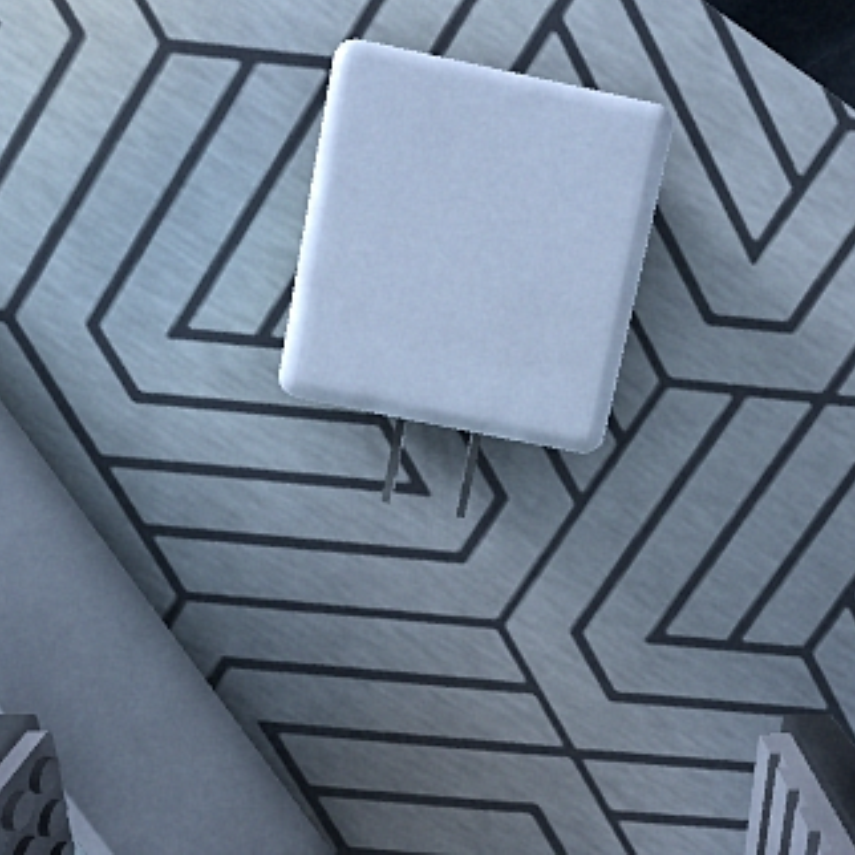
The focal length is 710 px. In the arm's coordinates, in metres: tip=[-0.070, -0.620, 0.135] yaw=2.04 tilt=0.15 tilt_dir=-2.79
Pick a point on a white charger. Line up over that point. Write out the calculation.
White charger: pixel (489, 213)
Spot straight below the gripper: (438, 568)
Offset right in the picture ≈ 0.009 m
Offset up in the picture ≈ 0.064 m
Picture right, in the arm's axes = (cos(yaw), sin(yaw)) = (cos(2.04), sin(2.04)) = (-0.452, 0.892)
Picture up, in the arm's axes = (-sin(yaw), cos(yaw)) = (-0.892, -0.452)
Move = offset right × picture right + offset up × picture up = 0.009 × (-0.452, 0.892) + 0.064 × (-0.892, -0.452) = (-0.061, -0.021) m
Goal = tip + move = (-0.070, -0.620) + (-0.061, -0.021) = (-0.131, -0.641) m
Length of the move = √((-0.061)² + (-0.021)²) = 0.065 m
Lined up before the move (within 0.02 m)? 0.065 ≥ 0.02, so no
